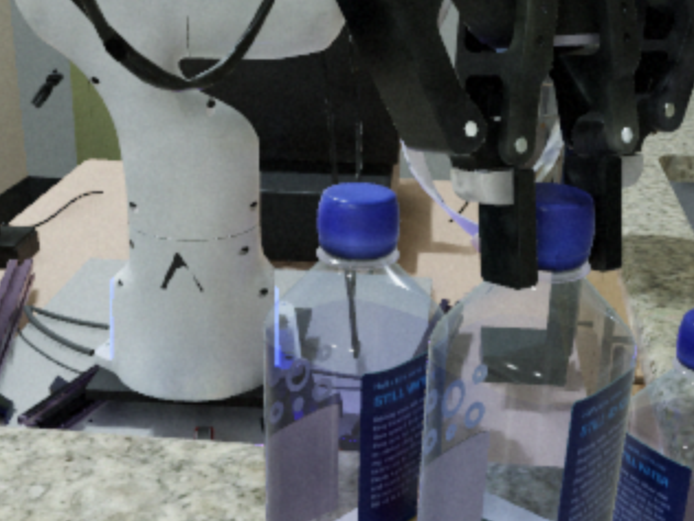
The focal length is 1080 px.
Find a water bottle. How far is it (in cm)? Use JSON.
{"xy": [519, 449], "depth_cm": 34.5}
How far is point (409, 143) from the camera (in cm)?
32.4
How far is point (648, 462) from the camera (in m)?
0.488
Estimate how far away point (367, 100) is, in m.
1.338
